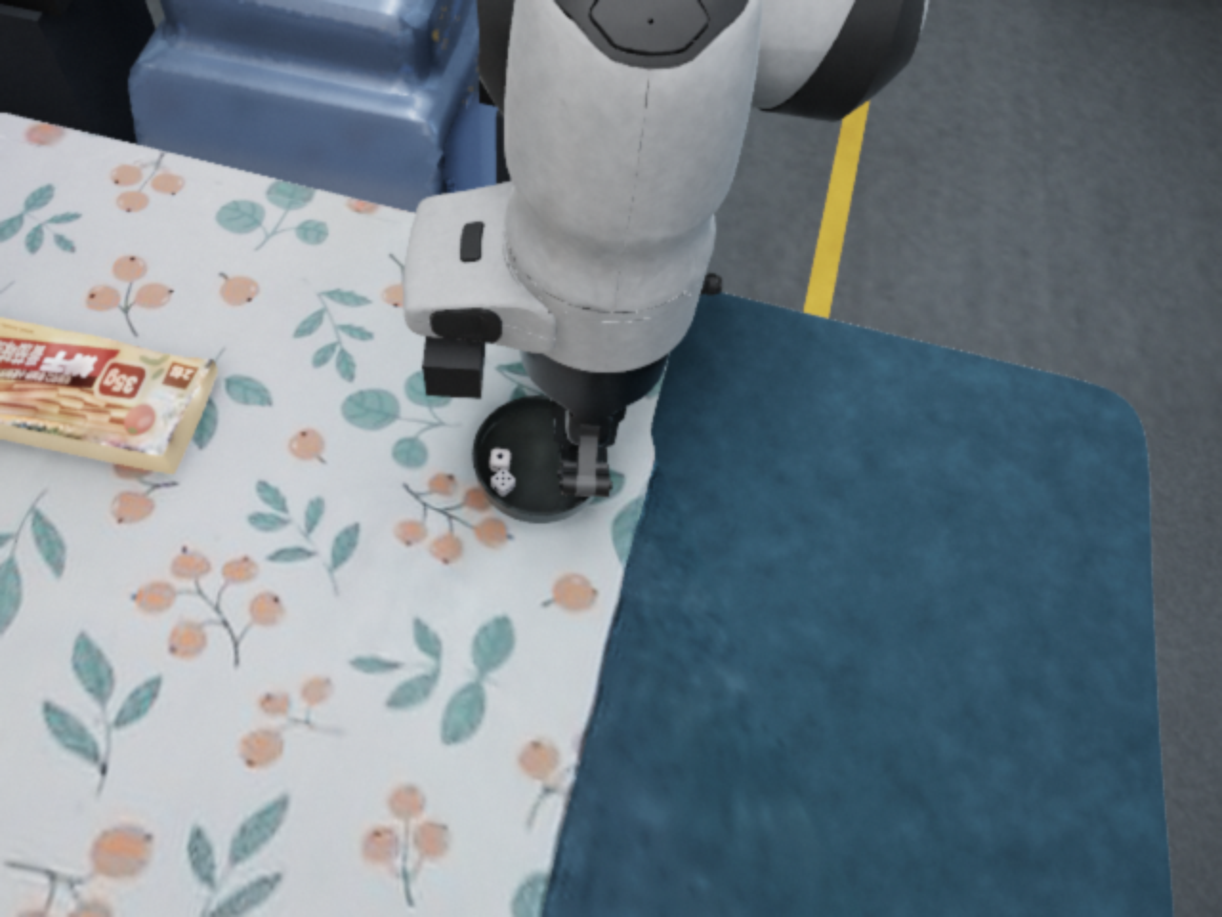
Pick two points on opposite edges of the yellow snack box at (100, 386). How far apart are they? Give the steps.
Physical size ≈ 7.6 cm
Opposite edges: (86, 456), (110, 338)
Size in the image = √((110 - 86)² + (456 - 338)²) = 120 px
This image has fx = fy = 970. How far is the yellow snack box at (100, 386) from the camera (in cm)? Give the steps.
Distance from the camera = focal length × physical size / size in the image = 970 × 7.6 / 120 = 61.4 cm
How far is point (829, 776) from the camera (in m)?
0.55
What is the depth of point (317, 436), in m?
0.61
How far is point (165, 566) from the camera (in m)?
0.56
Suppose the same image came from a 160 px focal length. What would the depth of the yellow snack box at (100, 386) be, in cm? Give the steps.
Distance from the camera = focal length × physical size / size in the image = 160 × 7.6 / 120 = 10.1 cm
